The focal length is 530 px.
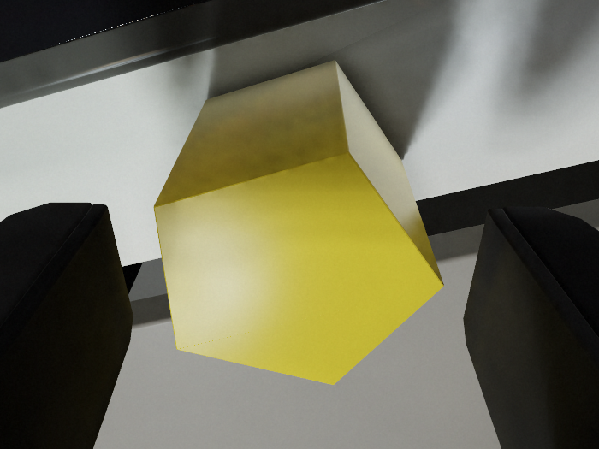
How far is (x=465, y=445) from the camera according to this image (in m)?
0.340

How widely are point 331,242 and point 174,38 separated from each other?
0.153ft

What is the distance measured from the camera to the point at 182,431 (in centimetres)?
33.6

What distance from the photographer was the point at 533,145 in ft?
0.337

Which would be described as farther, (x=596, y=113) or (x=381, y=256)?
(x=596, y=113)

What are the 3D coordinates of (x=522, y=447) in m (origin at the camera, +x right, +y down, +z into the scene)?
(0.025, 0.025, 0.060)

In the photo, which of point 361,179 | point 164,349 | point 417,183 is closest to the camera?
point 361,179

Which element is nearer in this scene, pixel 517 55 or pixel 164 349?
pixel 517 55

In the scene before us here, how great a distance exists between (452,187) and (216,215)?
0.059 m

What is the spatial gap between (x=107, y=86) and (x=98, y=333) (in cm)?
5.0

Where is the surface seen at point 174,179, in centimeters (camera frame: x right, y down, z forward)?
(-1.7, -0.6, 7.1)

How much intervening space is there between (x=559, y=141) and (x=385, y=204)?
5.6 centimetres

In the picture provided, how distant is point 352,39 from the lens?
0.303ft

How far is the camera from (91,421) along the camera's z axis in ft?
0.218

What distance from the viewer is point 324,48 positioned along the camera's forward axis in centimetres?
9.3

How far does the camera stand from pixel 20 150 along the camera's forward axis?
0.105 m

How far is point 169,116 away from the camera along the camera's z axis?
0.101 m
